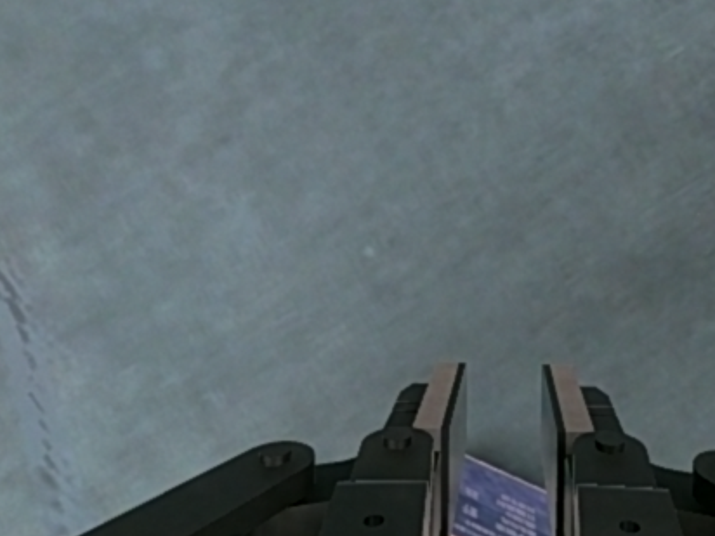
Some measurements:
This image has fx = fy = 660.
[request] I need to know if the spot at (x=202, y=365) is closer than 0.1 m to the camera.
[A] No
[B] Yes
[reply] [A]
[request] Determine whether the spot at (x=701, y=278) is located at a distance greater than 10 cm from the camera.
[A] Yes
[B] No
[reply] [A]
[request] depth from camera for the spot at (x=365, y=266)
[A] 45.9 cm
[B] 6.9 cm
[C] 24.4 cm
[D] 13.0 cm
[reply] [C]
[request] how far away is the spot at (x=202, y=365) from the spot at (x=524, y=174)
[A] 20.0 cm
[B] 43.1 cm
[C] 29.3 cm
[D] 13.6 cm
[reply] [D]
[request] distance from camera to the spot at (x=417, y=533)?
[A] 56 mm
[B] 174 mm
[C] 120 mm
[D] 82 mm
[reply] [D]
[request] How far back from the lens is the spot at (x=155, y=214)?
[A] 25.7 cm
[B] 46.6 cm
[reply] [A]
